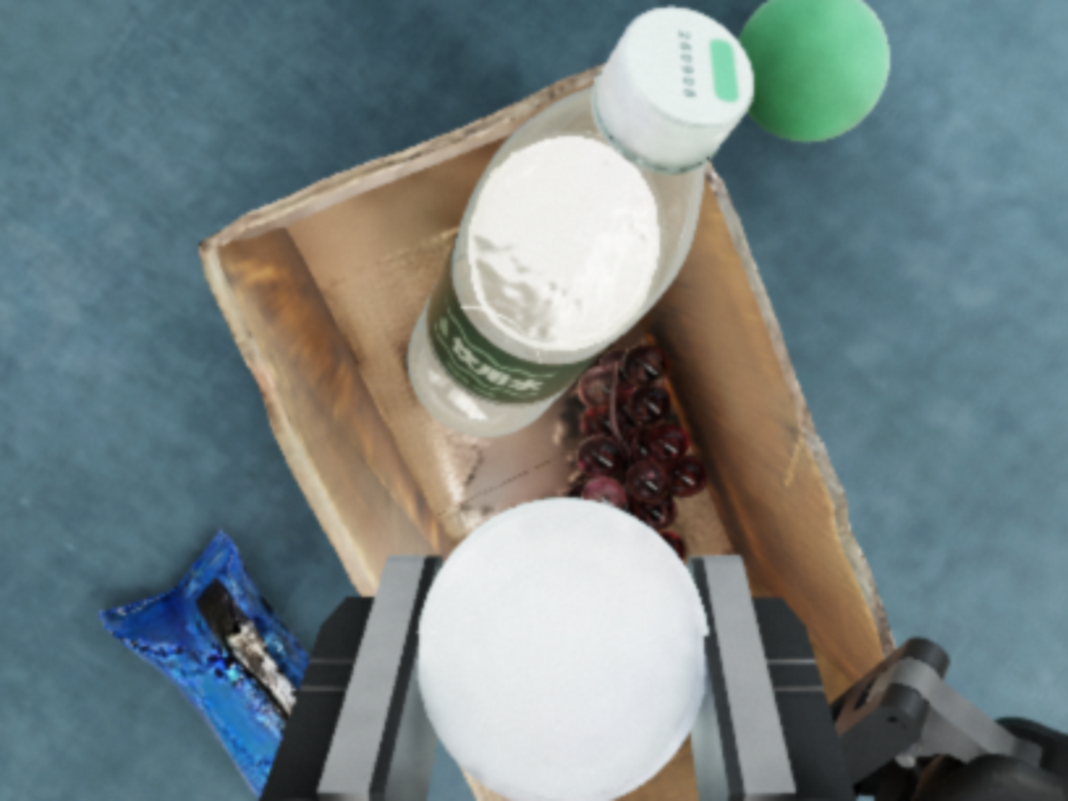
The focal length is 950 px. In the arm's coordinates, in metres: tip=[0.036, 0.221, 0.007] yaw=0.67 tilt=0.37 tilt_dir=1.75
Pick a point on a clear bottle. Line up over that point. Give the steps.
Clear bottle: pixel (488, 362)
Where the gripper would land: (546, 587)
Gap right in the image ≈ 0.005 m (measured parallel to the ground, though from here the point appears left of the landing spot)
Gap up in the image ≈ 0.001 m
Image right, in the arm's axes = (cos(yaw), sin(yaw)) = (cos(0.67), sin(0.67)) = (0.784, 0.621)
Image up, in the arm's axes = (-sin(yaw), cos(yaw)) = (-0.621, 0.784)
Move = gap right × image right + gap up × image up = 0.005 × (0.784, 0.621) + 0.001 × (-0.621, 0.784) = (0.003, 0.004) m
Target = tip + move = (0.036, 0.221) + (0.003, 0.004) = (0.039, 0.225) m
Length of the move = √(0.003² + 0.004²) = 0.005 m
Already lined up (within 0.02 m)? 0.005 < 0.02, so yes
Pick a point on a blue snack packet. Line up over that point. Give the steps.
Blue snack packet: pixel (192, 645)
Where the gripper would land: (546, 587)
Gap right in the image ≈ -0.112 m
Gap up in the image ≈ -0.128 m
Image right, in the arm's axes = (cos(yaw), sin(yaw)) = (cos(0.67), sin(0.67)) = (0.784, 0.621)
Image up, in the arm's axes = (-sin(yaw), cos(yaw)) = (-0.621, 0.784)
Move = gap right × image right + gap up × image up = -0.112 × (0.784, 0.621) + (-0.128) × (-0.621, 0.784) = (-0.008, -0.170) m
Target = tip + move = (0.036, 0.221) + (-0.008, -0.170) = (0.028, 0.051) m
Length of the move = √((-0.008)² + (-0.170)²) = 0.170 m
Already lined up (within 0.02 m)? 0.170 ≥ 0.02, so no
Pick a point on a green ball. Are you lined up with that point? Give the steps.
Green ball: pixel (828, 92)
Where the gripper would land: (546, 587)
Gap right in the image ≈ 0.144 m
Gap up in the image ≈ 0.095 m
Image right, in the arm's axes = (cos(yaw), sin(yaw)) = (cos(0.67), sin(0.67)) = (0.784, 0.621)
Image up, in the arm's axes = (-sin(yaw), cos(yaw)) = (-0.621, 0.784)
Move = gap right × image right + gap up × image up = 0.144 × (0.784, 0.621) + 0.095 × (-0.621, 0.784) = (0.054, 0.164) m
Target = tip + move = (0.036, 0.221) + (0.054, 0.164) = (0.090, 0.385) m
Length of the move = √(0.054² + 0.164²) = 0.173 m
Lined up (within 0.02 m)? 0.173 ≥ 0.02, so no
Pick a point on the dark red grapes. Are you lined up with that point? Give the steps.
Dark red grapes: pixel (637, 407)
Where the gripper would land: (546, 587)
Gap right in the image ≈ 0.074 m
Gap up in the image ≈ -0.036 m (measured parallel to the ground, though from here the point appears above the landing spot)
Image right, in the arm's axes = (cos(yaw), sin(yaw)) = (cos(0.67), sin(0.67)) = (0.784, 0.621)
Image up, in the arm's axes = (-sin(yaw), cos(yaw)) = (-0.621, 0.784)
Move = gap right × image right + gap up × image up = 0.074 × (0.784, 0.621) + (-0.036) × (-0.621, 0.784) = (0.080, 0.018) m
Target = tip + move = (0.036, 0.221) + (0.080, 0.018) = (0.116, 0.239) m
Length of the move = √(0.080² + 0.018²) = 0.082 m
Lined up (within 0.02 m)? 0.082 ≥ 0.02, so no
